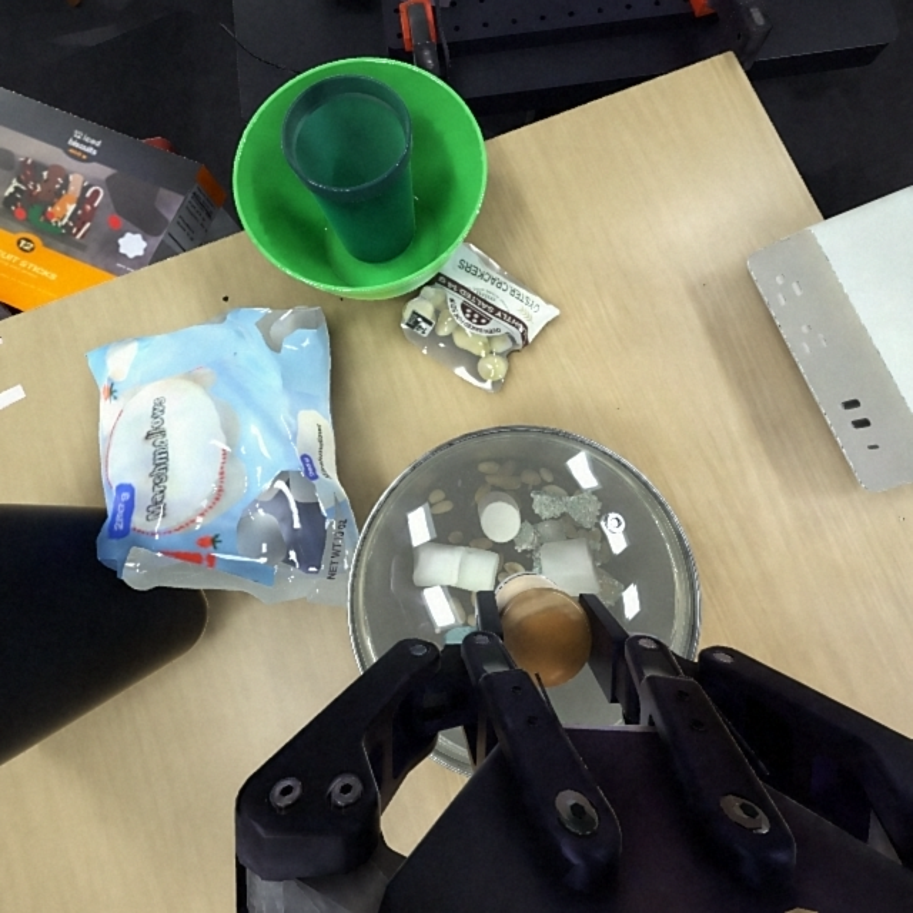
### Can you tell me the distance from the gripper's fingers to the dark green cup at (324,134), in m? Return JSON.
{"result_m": 0.308}

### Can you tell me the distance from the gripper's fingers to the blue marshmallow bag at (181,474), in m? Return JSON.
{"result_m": 0.193}

